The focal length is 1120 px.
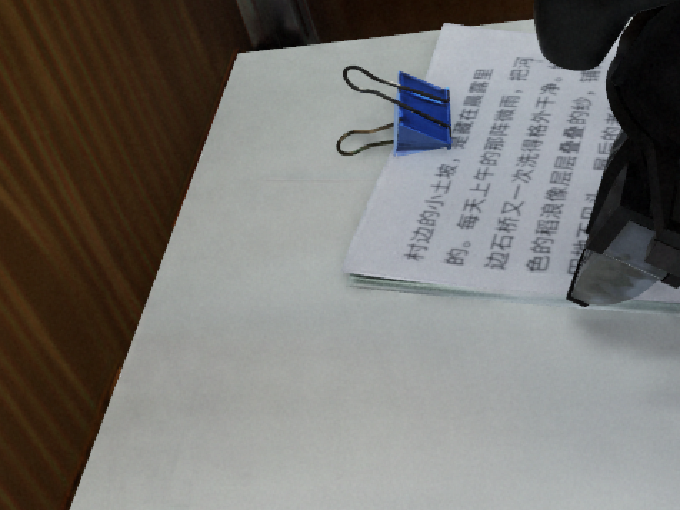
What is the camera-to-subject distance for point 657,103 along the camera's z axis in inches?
16.08

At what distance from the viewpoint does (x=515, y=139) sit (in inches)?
24.18

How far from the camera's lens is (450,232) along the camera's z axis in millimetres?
574

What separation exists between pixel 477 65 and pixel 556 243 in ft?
0.52

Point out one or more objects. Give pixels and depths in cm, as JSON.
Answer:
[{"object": "blue binder clip", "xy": [412, 102], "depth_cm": 62.9}]

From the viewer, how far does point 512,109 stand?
2.075ft

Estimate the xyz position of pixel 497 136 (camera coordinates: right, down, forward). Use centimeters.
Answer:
(8.8, -6.6, 61.9)

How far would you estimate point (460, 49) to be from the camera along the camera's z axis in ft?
2.23

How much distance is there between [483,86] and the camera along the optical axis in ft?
2.14

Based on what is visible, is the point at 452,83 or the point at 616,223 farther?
the point at 452,83

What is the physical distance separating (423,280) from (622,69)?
173 millimetres

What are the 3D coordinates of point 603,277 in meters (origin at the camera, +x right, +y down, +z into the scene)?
(0.108, 0.009, 0.461)

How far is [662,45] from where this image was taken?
0.40 meters

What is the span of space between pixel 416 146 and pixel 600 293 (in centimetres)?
18.2

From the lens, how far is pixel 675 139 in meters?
0.41

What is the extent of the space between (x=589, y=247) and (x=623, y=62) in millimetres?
74

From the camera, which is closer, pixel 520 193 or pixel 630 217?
pixel 630 217

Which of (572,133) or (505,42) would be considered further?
(505,42)
